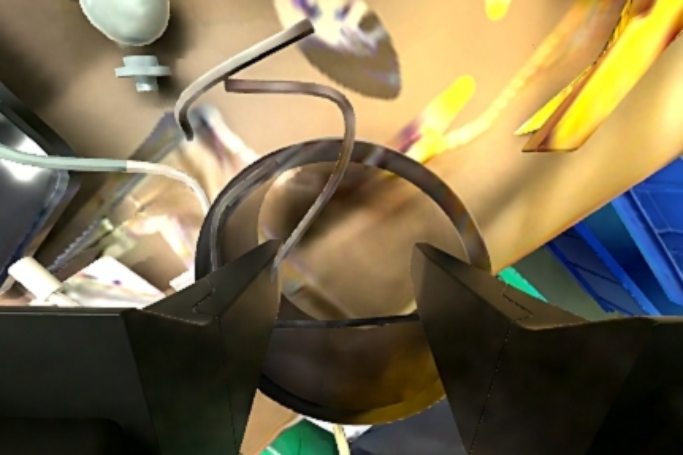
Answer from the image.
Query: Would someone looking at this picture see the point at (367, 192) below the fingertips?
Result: No
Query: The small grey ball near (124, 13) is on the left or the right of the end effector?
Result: Left
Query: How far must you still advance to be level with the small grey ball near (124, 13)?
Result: Approximately 3.4 cm
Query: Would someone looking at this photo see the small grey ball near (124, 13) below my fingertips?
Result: No
